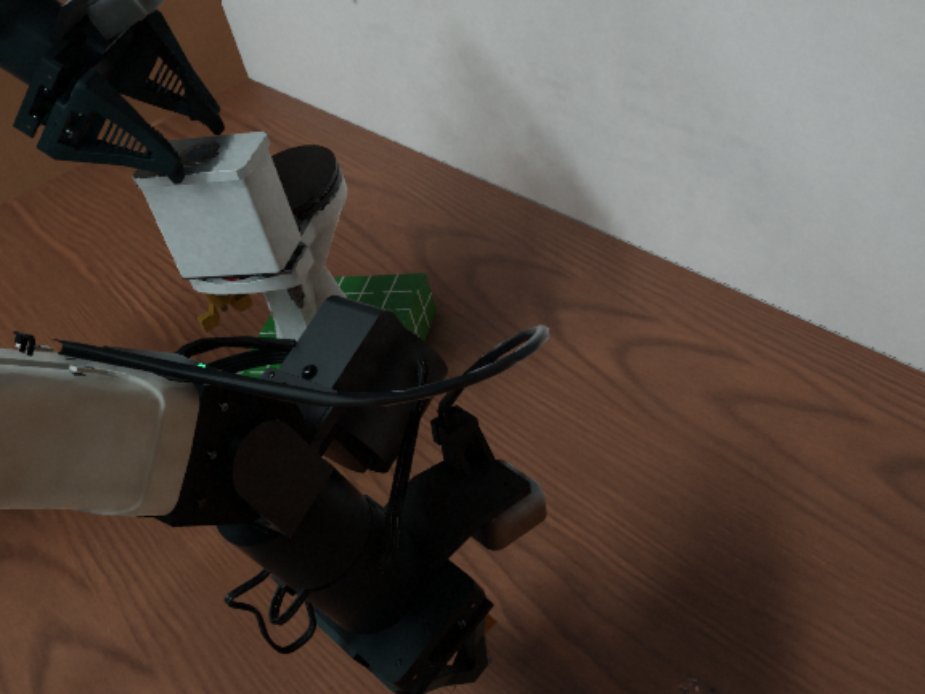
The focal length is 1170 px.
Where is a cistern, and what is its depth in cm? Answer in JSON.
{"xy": [204, 225], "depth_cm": 80.5}
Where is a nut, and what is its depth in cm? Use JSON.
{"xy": [204, 318], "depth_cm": 87.2}
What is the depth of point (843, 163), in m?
0.809
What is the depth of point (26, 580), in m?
0.884
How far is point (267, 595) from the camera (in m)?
0.820
